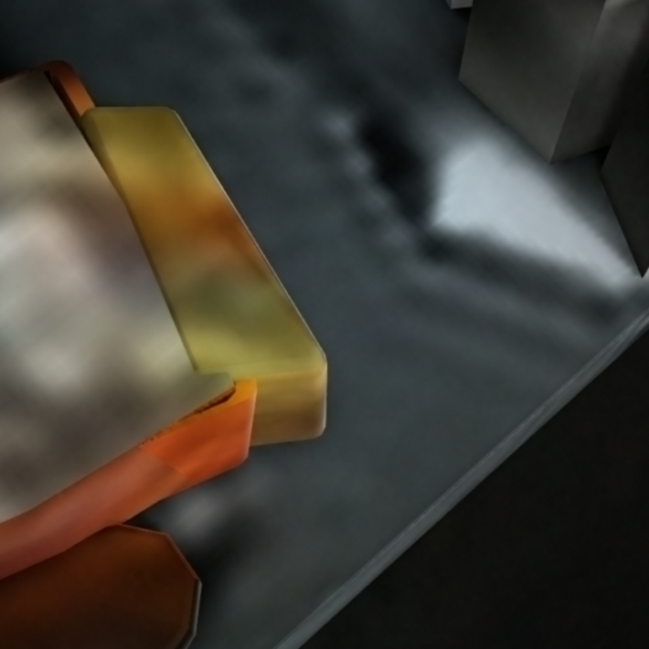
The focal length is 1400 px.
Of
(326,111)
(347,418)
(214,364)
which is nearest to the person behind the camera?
(214,364)

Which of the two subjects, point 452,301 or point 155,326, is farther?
point 452,301

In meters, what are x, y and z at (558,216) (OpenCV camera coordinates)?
(0.070, -0.032, 0.417)

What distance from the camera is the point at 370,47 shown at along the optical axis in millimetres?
437

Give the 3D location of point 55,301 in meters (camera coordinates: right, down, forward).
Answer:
(-0.065, -0.006, 0.340)

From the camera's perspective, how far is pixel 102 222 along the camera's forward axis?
1.140 feet

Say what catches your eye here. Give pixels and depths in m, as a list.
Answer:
- orange container [206, 450]: 0.359 m
- yellow block [152, 178]: 0.351 m

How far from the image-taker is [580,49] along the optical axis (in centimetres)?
36.4

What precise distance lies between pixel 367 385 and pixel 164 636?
91 mm

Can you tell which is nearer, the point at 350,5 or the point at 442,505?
the point at 442,505

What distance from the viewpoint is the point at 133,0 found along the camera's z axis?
0.442 meters

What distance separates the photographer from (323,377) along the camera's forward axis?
1.122ft

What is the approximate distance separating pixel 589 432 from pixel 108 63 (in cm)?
24.3

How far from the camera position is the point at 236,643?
14.68 inches

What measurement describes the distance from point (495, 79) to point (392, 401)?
10.1 cm

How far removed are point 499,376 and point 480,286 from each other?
2.8 centimetres

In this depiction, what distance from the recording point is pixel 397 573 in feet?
1.753

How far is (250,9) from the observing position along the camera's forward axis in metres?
0.441
